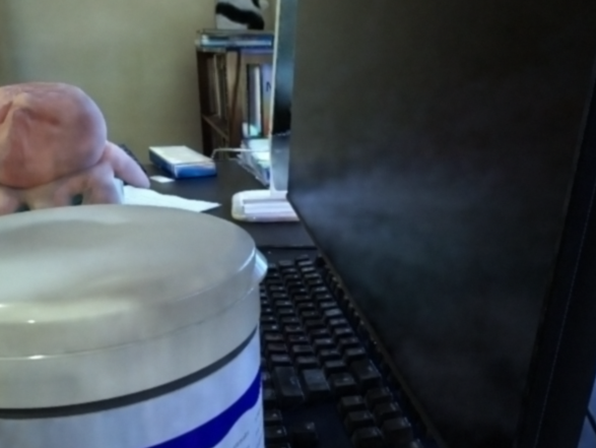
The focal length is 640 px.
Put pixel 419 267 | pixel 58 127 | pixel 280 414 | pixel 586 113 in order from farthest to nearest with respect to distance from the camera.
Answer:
pixel 58 127 > pixel 280 414 > pixel 419 267 > pixel 586 113

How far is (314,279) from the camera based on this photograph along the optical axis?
0.643m

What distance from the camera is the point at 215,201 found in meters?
1.125

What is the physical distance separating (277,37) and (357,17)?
0.580 m

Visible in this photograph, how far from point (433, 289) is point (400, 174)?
3.11 inches

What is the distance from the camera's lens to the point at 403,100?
0.357 metres

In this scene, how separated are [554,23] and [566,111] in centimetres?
3.1

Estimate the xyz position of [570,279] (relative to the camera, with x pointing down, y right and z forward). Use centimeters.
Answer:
(1.9, 9.3, 20.9)

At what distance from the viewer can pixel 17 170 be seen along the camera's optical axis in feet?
1.973

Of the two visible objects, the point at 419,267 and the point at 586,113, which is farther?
the point at 419,267

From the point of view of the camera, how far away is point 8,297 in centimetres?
16.1

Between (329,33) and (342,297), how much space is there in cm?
23.8

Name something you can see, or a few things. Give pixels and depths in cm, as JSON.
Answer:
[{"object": "black computer monitor", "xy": [418, 135], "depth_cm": 33.2}]

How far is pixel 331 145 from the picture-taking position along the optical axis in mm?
526

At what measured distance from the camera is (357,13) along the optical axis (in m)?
0.453

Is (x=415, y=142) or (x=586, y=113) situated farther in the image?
(x=415, y=142)

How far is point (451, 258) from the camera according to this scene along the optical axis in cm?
28.8

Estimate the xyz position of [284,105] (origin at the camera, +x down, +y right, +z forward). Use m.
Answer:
(-0.190, -0.017, 1.062)
